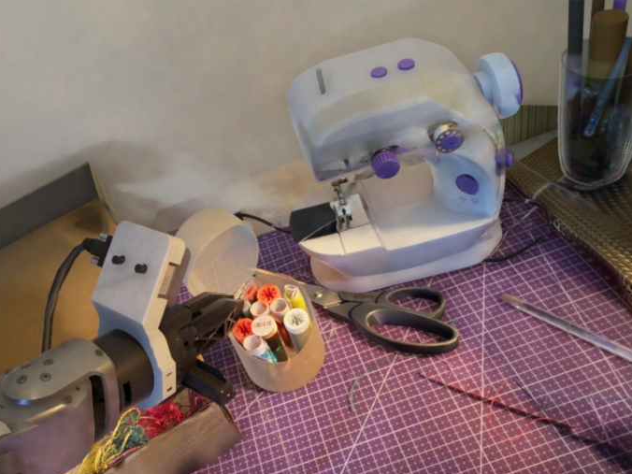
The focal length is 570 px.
[INFO] the pens at (608, 36) z distance from camera: 46.8 centimeters
[INFO] the spot at pixel (337, 150)/the black handled scissors at (356, 314) closer to camera: The spot at pixel (337, 150)
[INFO] Distance (the black handled scissors at (356, 314), the white mini sewing machine at (379, 228)): 7.5 centimeters
[INFO] the white mini sewing machine at (379, 228) depth (from camera): 50.2 centimeters
[INFO] the spot at pixel (512, 465) depth estimate: 41.3 centimeters
[INFO] the spot at pixel (311, 128) camera range: 40.9 centimeters
